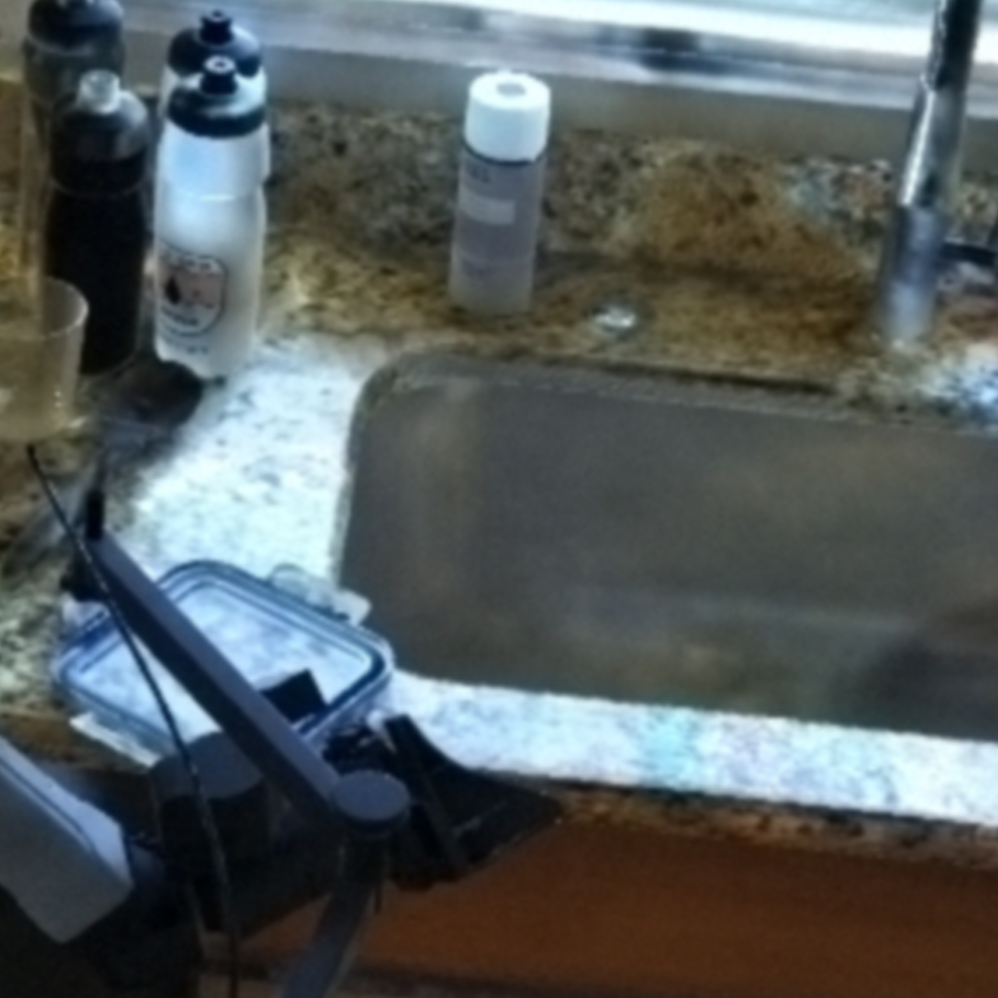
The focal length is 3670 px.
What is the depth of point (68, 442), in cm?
254.4
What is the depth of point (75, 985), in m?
2.466
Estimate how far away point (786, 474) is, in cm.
273.4
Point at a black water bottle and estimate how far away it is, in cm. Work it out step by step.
Position in the image: (82, 253)
Edge pixels: (42, 255), (147, 255)
Span in pixels = 147 - 42 = 105 px
True span ≈ 7.3 cm
Depth = focal length · true span / span in pixels = 3670 · 7.3 / 105 = 255.2 cm
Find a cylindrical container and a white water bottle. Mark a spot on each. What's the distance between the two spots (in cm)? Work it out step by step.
Cylindrical container: at (477, 278), depth ≈ 269.6 cm
White water bottle: at (197, 211), depth ≈ 254.4 cm
Gap across the image ≈ 20.5 cm
Depth gap = 269.6 - 254.4 = 15.2 cm
Total distance = √(gap across the image² + depth gap²) = √(20.5² + 15.2²) = 25.5 cm
